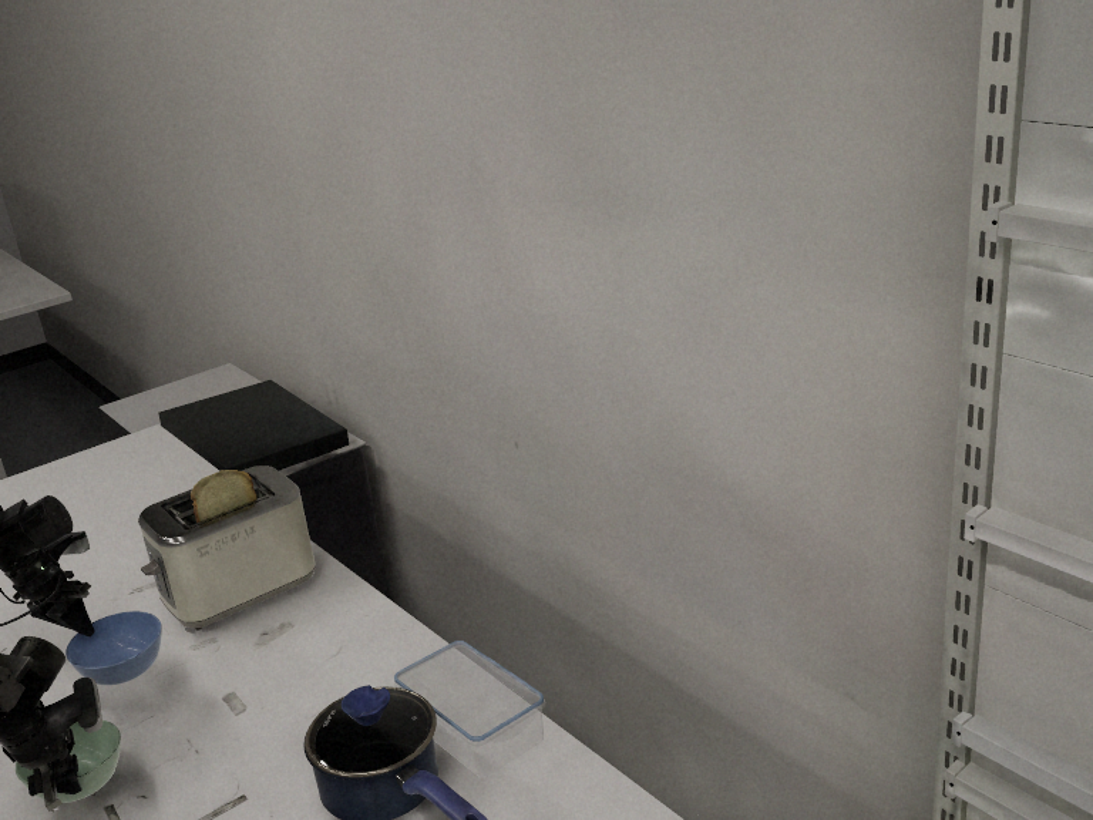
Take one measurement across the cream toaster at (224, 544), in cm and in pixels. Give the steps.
Real size ≈ 26.3 cm
Edges: (154, 576), (303, 510)
Apparent size = √((303 − 154)² + (576 − 510)²) = 163 px
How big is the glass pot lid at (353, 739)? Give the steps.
Real size ≈ 17.1 cm
Edges: (311, 761), (429, 702)
Apparent size = √((429 − 311)² + (761 − 702)²) = 132 px
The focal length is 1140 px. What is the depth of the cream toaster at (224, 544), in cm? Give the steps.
Depth = focal length × real size ÷ apparent size = 1140 × 26.3 ÷ 163 = 183.9 cm
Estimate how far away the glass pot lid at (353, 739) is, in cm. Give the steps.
Depth = focal length × real size ÷ apparent size = 1140 × 17.1 ÷ 132 = 147.7 cm
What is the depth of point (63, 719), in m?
1.391
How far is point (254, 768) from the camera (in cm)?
158.4
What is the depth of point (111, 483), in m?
2.427
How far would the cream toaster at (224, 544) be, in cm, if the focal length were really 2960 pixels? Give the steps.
Depth = focal length × real size ÷ apparent size = 2960 × 26.3 ÷ 163 = 477.6 cm
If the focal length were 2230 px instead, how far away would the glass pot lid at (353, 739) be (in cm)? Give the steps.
Depth = focal length × real size ÷ apparent size = 2230 × 17.1 ÷ 132 = 288.9 cm
